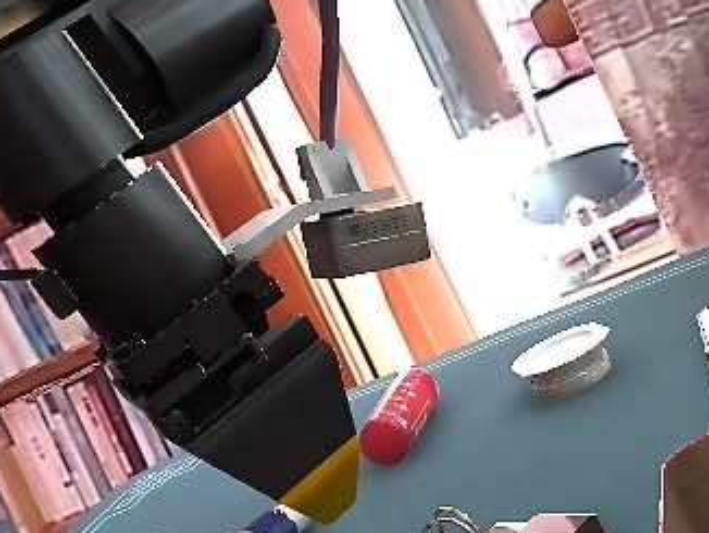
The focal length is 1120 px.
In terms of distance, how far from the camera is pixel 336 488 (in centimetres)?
40.3

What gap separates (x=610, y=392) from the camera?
648 millimetres

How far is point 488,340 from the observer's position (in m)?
0.89

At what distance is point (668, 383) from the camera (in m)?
0.62

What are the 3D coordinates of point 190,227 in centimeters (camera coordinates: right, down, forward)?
(-6.0, -1.4, 41.2)

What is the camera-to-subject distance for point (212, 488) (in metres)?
0.87

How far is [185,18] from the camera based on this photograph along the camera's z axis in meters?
0.42

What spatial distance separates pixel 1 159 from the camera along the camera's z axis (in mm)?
390

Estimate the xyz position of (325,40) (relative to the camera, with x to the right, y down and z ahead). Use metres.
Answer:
(-0.011, -0.088, 0.436)

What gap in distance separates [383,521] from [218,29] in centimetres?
32.1

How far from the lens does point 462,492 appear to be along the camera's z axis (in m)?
0.62

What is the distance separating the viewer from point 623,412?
609 millimetres

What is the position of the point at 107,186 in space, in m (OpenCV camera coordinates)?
(-0.088, -0.029, 0.406)
